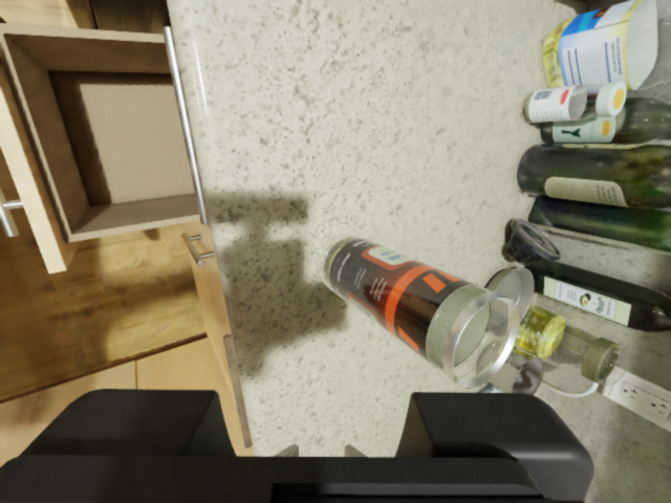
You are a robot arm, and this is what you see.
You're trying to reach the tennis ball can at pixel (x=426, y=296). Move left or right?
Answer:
Right, I think.
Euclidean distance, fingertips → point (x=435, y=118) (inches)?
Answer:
Distance is 16.4 in.
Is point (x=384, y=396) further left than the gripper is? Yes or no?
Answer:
no
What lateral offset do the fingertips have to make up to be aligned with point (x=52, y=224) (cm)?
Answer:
About 33.0 cm left, I think.
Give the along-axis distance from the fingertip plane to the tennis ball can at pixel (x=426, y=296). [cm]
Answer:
Something like 12.4 cm.
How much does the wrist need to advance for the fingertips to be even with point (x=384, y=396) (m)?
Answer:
It's 0.326 m.
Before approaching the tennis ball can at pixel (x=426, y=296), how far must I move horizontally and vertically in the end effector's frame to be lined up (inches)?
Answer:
It's 3.0 in right and 0.5 in up in the gripper's frame.
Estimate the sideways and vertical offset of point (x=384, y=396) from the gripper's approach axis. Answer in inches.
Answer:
Aligning the claw with point (x=384, y=396) in the gripper's frame takes 3.5 in right and 10.6 in down.
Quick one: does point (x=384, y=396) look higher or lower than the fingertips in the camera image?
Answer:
In the camera image, point (x=384, y=396) appears higher than the fingertips.
